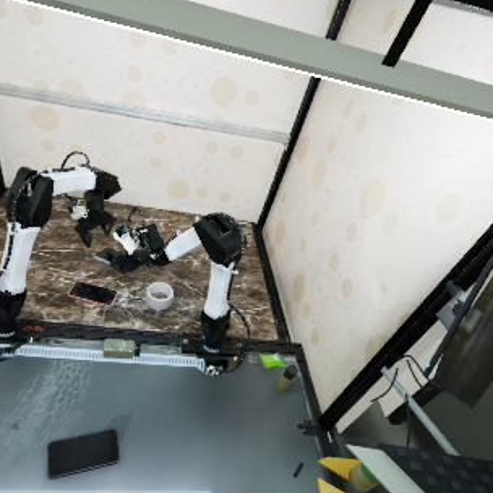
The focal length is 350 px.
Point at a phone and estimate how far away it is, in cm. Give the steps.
Location: (78, 450)
Edge pixels: (78, 436), (86, 471)
Size in pixels = √((86 − 78)² + (471 − 436)²) = 36 px
Real size ≈ 8.2 cm
Distance from the camera = focal length × real size ÷ size in pixels = 350 × 8.2 ÷ 36 = 79.7 cm
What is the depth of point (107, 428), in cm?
88.1
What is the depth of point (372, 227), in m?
0.896
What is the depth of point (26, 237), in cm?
89.3
